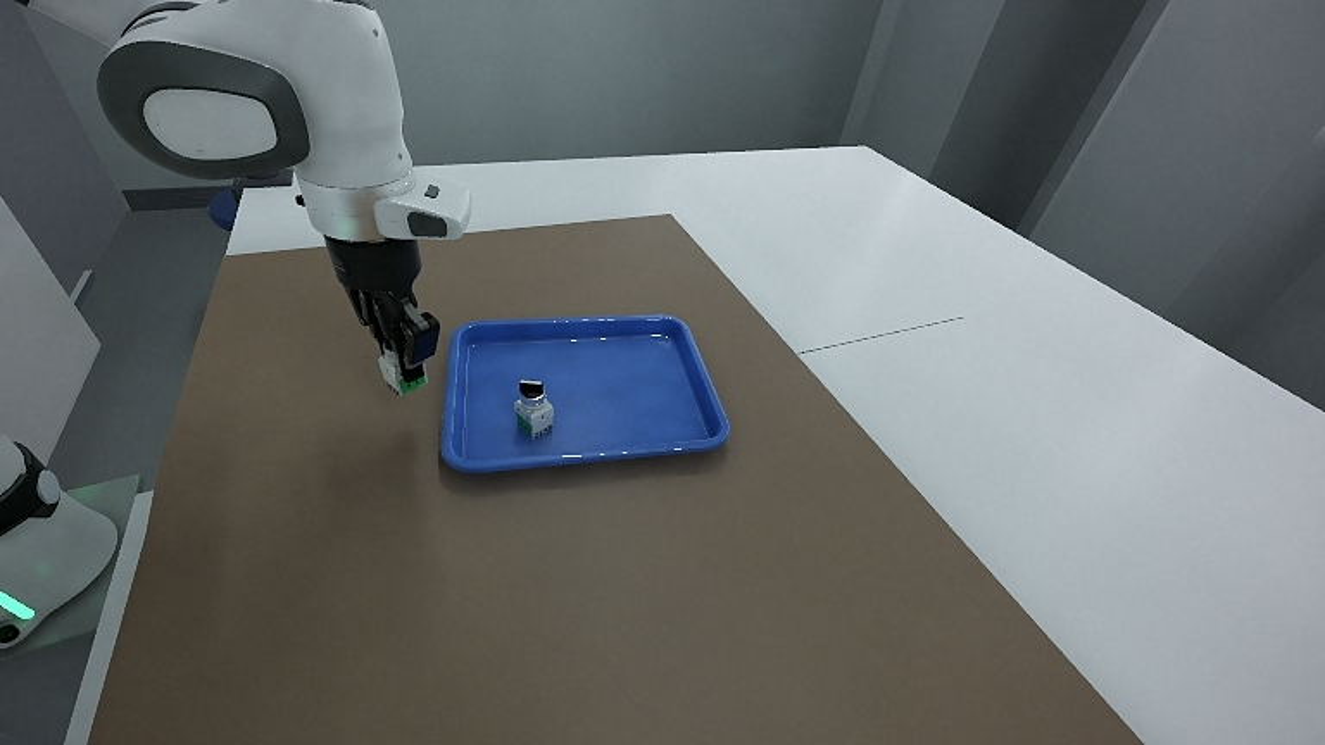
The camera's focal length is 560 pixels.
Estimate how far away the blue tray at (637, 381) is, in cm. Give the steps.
True size ≈ 33.0 cm
Edge pixels: (445, 398), (712, 383)
Size in pixels = sqrt((712 - 445)^2 + (398 - 383)^2) = 267 px
Distance = focal length * true size / size in pixels = 560 * 33.0 / 267 = 69.2 cm
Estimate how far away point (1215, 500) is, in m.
0.727
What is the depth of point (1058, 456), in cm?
75.6
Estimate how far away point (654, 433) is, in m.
0.695
